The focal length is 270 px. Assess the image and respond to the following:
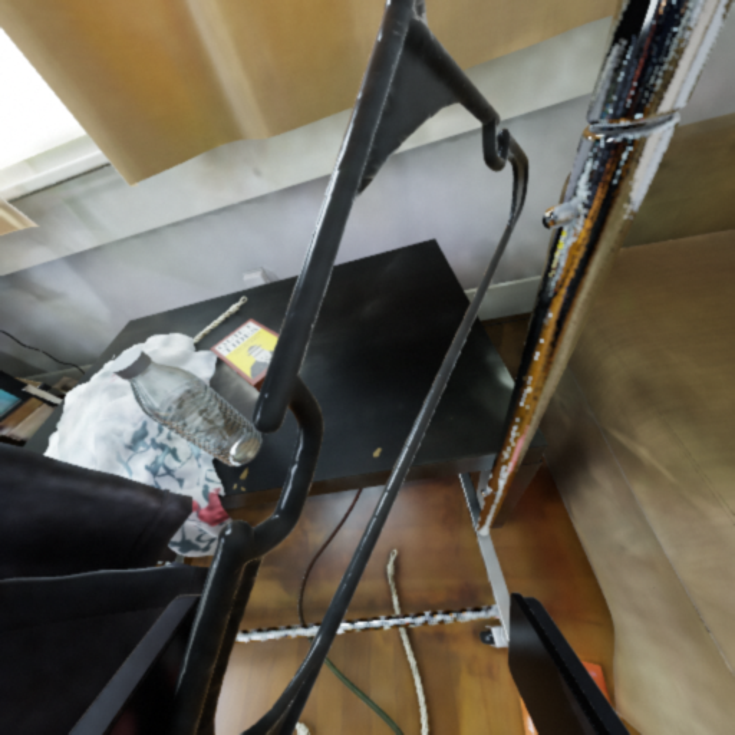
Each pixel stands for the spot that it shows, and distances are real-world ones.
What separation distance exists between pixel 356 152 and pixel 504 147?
157mm

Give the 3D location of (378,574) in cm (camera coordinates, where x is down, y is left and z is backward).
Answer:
(48.7, -2.5, -63.2)

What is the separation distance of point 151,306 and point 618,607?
5.089 feet

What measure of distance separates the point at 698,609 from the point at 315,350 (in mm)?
562

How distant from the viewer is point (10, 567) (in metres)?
0.109

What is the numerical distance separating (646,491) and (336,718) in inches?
26.42

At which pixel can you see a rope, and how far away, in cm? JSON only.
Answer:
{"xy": [419, 688], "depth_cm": 50.0}

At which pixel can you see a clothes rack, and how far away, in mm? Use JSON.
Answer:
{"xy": [663, 38], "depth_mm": 65}

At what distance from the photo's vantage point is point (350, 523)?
71.8 cm

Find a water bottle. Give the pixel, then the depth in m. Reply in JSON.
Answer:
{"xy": [174, 385], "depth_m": 0.272}

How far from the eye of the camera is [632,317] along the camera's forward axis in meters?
0.382

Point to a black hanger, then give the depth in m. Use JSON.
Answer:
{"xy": [405, 71], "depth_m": 0.073}

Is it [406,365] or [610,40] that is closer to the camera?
[610,40]

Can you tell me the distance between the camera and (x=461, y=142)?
67.7cm

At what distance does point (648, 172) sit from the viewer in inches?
3.33

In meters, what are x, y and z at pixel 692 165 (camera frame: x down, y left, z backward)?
(-0.323, -0.521, -0.432)

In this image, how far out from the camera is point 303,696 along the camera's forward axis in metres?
0.091

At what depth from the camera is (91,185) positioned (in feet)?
2.406

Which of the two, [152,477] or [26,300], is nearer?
[152,477]

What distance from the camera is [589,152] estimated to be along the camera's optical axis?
8.7cm

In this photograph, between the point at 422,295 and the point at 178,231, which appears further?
the point at 178,231
